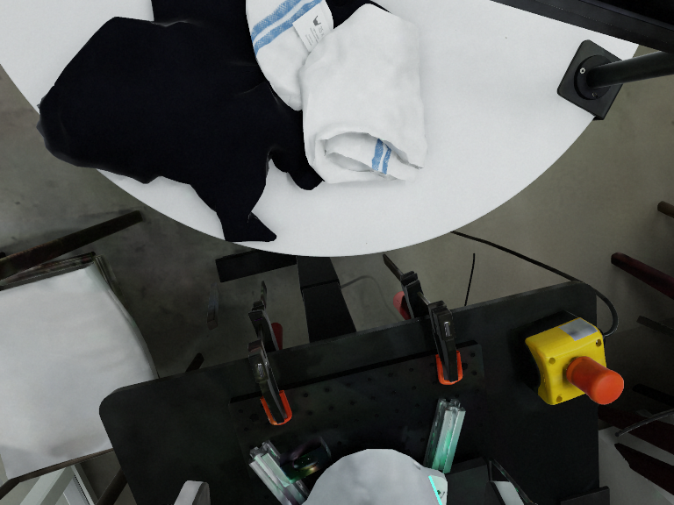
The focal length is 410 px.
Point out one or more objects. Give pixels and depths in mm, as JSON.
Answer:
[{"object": "yellow emergency stop box", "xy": [556, 345], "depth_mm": 452}, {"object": "white cloth", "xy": [363, 127], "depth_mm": 473}, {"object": "black stand", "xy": [586, 75], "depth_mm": 563}]

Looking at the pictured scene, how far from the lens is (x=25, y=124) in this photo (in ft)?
3.745

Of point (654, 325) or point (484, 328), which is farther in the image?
point (654, 325)

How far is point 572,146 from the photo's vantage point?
1333 millimetres

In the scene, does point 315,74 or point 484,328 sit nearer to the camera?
point 315,74

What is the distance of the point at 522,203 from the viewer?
1.362 metres

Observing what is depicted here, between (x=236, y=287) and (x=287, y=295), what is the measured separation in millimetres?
165

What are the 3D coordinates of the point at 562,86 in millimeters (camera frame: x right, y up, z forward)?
(310, 229, 568)

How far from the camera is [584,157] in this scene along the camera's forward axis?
53.01 inches

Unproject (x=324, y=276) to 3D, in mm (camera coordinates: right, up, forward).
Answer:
(-27, -52, 891)

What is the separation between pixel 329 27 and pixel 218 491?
57.8 cm

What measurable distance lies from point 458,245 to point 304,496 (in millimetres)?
1039

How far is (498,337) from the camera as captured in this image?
506 mm

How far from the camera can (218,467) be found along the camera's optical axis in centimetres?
50.3

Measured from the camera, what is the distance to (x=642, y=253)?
1.459 meters

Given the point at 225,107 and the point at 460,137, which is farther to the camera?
the point at 460,137

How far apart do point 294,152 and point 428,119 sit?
0.194 meters

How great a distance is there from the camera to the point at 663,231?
1.446 meters
